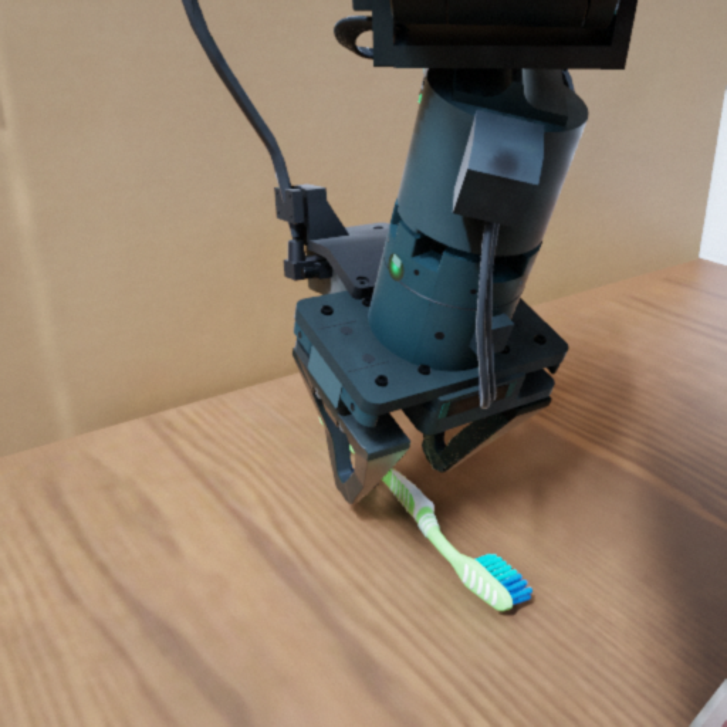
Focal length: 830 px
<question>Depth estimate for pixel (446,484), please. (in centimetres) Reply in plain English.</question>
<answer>As far as I can tell, pixel (446,484) is 43.4 cm from the camera.</answer>
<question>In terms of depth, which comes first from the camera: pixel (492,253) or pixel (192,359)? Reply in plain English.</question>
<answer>From the camera's viewpoint, the closer of pixel (492,253) and pixel (192,359) is pixel (492,253).</answer>
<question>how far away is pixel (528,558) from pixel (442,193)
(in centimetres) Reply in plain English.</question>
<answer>As the crow flies, pixel (442,193) to pixel (528,558) is 18.2 cm.</answer>
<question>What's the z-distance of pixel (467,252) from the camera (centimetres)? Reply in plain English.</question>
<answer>Pixel (467,252) is at a depth of 29.1 cm.</answer>
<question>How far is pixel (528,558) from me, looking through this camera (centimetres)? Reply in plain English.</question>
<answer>The distance from the camera to pixel (528,558) is 37.9 cm.</answer>
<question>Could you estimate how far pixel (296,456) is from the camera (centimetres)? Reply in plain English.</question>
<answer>Pixel (296,456) has a depth from the camera of 46.1 cm.</answer>
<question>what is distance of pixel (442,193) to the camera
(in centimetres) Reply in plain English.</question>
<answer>The range from the camera to pixel (442,193) is 28.2 cm.</answer>
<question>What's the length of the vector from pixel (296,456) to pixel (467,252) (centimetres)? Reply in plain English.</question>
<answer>The actual distance between pixel (296,456) and pixel (467,252) is close to 20.6 cm.</answer>
